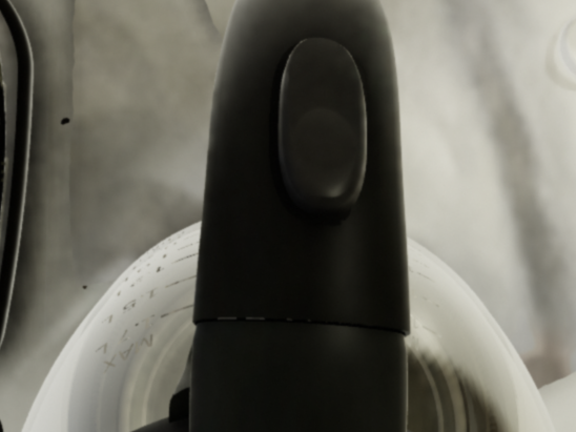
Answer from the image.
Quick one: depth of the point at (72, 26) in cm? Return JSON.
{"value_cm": 33.3}
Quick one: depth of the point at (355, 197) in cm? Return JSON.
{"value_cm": 13.5}
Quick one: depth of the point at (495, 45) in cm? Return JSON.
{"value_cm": 31.8}
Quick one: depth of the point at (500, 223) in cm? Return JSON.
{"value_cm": 33.1}
